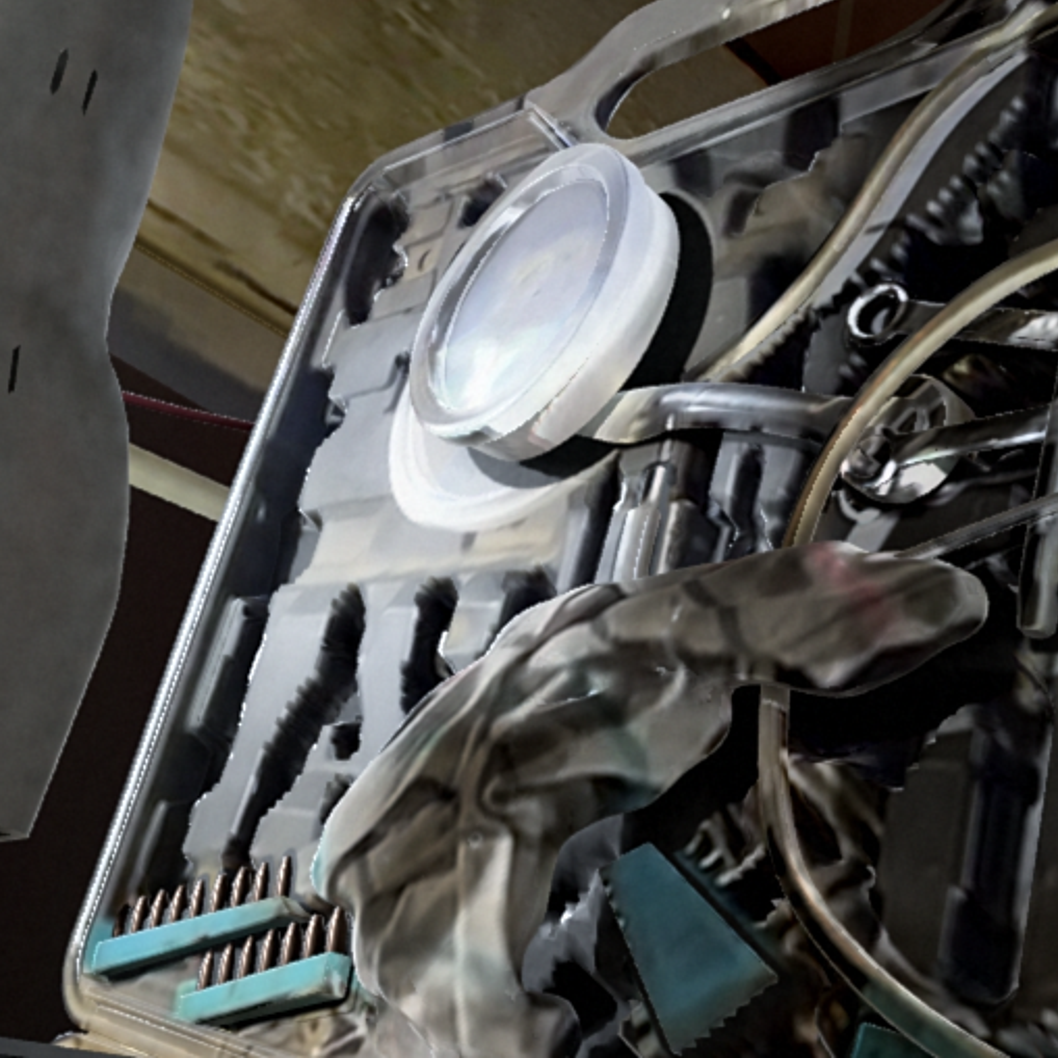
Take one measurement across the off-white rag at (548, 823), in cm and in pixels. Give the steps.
Real size ~ 14.3 cm
Edges: (382, 1001), (814, 542)
Size in the image = sqrt((814 - 382)**2 + (1001 - 542)**2) = 630 px
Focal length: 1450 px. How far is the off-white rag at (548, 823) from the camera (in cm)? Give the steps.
Distance = focal length * real size / size in the image = 1450 * 14.3 / 630 = 32.9 cm
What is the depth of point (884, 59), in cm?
40.4
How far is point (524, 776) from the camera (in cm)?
33.2
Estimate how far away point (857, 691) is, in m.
0.317
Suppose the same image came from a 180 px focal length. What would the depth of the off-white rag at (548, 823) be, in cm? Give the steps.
Distance = focal length * real size / size in the image = 180 * 14.3 / 630 = 4.1 cm
